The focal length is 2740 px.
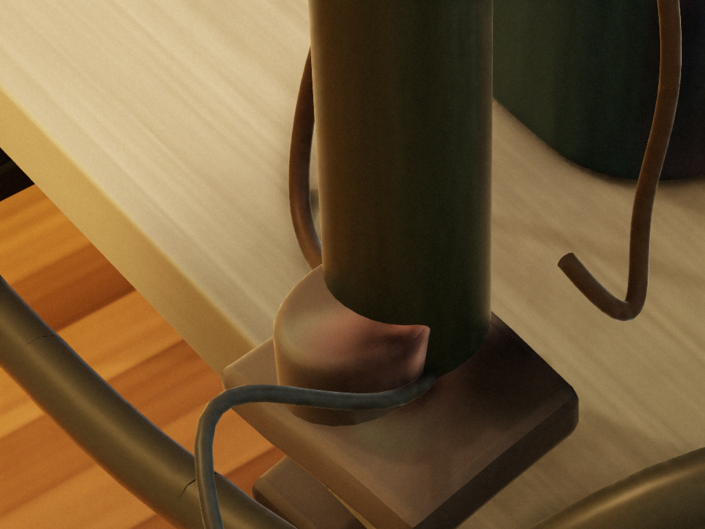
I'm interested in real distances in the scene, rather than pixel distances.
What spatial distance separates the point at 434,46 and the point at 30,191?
137.7 cm

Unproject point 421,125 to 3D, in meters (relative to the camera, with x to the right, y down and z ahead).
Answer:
(0.014, -0.028, 0.558)

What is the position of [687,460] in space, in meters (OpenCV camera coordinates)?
(0.068, 0.040, 0.560)

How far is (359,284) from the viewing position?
595mm

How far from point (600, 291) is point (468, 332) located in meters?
0.036

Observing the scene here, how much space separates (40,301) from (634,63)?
120.1 cm

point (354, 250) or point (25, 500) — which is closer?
point (354, 250)

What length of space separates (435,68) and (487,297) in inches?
3.00

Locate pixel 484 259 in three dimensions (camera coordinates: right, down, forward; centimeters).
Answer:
(2.9, -0.1, 59.5)

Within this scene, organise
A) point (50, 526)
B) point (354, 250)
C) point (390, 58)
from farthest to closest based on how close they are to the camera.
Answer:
point (50, 526), point (354, 250), point (390, 58)

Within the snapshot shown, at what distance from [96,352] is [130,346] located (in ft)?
0.073

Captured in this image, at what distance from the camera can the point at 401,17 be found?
53.8 cm

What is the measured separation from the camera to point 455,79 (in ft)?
1.810

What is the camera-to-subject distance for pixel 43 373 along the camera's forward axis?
0.708 metres

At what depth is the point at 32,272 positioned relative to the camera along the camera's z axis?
184.4 centimetres

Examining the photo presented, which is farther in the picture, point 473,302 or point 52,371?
point 52,371

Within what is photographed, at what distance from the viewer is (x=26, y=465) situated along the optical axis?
1724 millimetres

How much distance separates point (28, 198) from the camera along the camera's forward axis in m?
1.895

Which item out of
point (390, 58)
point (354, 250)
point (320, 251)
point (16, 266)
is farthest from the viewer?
point (16, 266)

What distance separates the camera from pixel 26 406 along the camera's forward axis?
175.9 cm

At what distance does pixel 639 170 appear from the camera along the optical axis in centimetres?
68.2

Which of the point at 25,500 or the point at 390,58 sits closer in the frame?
the point at 390,58

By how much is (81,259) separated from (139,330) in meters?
0.080
